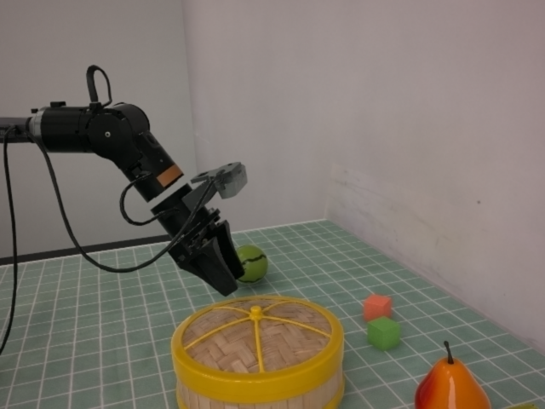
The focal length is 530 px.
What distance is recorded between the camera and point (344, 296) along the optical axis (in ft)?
3.096

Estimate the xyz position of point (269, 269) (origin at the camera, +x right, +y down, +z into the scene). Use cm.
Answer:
(-0.6, 13.4, 108.4)

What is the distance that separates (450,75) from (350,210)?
0.499m

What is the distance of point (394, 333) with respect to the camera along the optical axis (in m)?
0.763

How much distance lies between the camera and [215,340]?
63.5 cm

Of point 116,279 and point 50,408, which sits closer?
point 50,408

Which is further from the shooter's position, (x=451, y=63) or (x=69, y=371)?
(x=451, y=63)

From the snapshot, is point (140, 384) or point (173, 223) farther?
point (140, 384)

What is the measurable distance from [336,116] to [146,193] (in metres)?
0.773

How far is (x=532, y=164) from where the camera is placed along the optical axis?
2.355 ft

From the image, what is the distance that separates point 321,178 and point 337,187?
106 mm

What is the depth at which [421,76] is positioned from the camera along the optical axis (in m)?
0.937

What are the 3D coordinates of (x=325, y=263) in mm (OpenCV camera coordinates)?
(111, 124, 1100)

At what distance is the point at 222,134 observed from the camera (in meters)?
2.600

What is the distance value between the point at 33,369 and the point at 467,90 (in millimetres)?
777

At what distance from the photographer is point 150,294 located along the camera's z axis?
3.264 ft

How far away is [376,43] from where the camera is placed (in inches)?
42.23

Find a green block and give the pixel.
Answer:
(383, 339)
